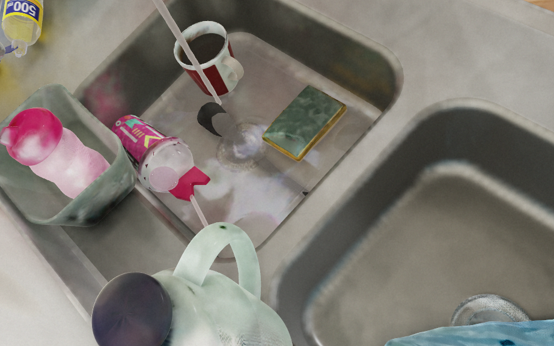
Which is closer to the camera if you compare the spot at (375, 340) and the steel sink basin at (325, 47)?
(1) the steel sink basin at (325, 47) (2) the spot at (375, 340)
2
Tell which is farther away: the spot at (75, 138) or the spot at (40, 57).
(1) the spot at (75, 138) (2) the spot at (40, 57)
2
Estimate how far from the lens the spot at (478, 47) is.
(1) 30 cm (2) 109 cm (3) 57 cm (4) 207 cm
3
